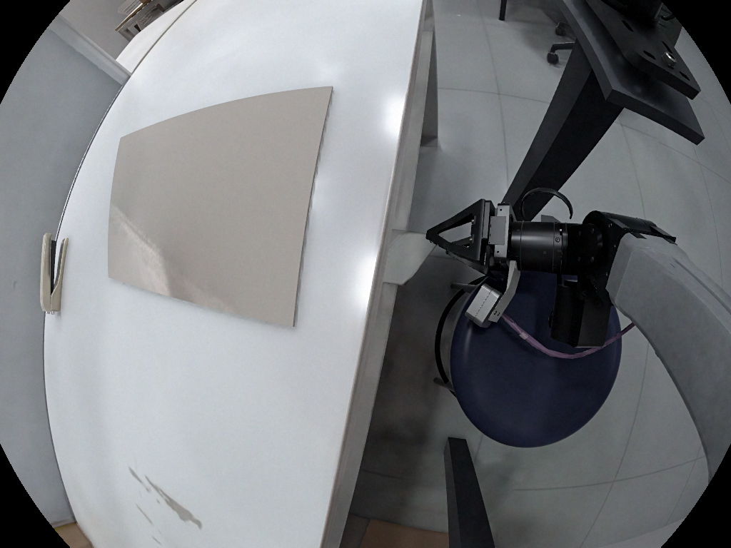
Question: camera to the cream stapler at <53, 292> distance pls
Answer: 18.9 cm

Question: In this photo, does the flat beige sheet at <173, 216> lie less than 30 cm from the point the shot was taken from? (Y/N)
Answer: Y

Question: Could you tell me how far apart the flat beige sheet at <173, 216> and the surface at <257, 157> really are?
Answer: 7.2 cm

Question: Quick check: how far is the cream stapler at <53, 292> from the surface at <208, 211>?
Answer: 31.3 cm

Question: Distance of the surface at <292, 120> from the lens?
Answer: 14.1 cm

